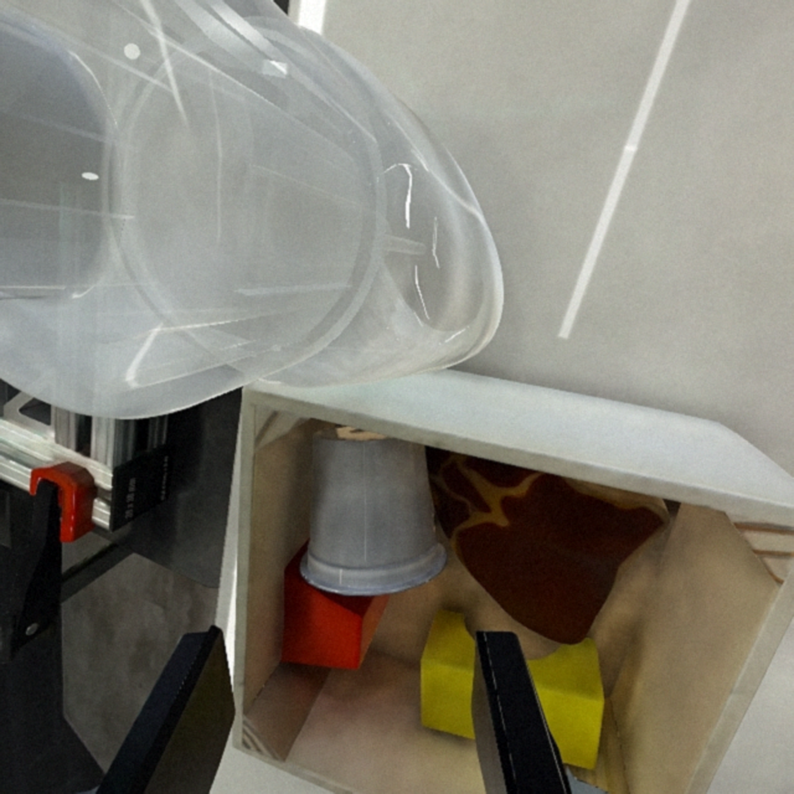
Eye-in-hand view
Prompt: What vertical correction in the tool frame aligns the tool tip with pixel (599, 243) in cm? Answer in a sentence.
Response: To bring the jaws onto pixel (599, 243) vertically in the wrist view, the gripper should travel 7.9 centimeters up.

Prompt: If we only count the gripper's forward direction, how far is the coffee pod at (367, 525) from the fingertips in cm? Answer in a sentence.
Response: Along the tool axis, the coffee pod at (367, 525) sits beyond the tool tip by 4.8 centimeters.

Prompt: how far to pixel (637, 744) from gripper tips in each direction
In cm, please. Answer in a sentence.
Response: Reaching pixel (637, 744) means the fingers travel 8.5 centimeters right, 7.2 centimeters down and 3.4 centimeters forward.

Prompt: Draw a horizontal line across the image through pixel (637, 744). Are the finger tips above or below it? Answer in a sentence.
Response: In the image, the finger tips are above pixel (637, 744).

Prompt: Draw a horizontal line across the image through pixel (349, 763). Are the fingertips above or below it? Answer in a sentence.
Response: In the image, the fingertips are above pixel (349, 763).

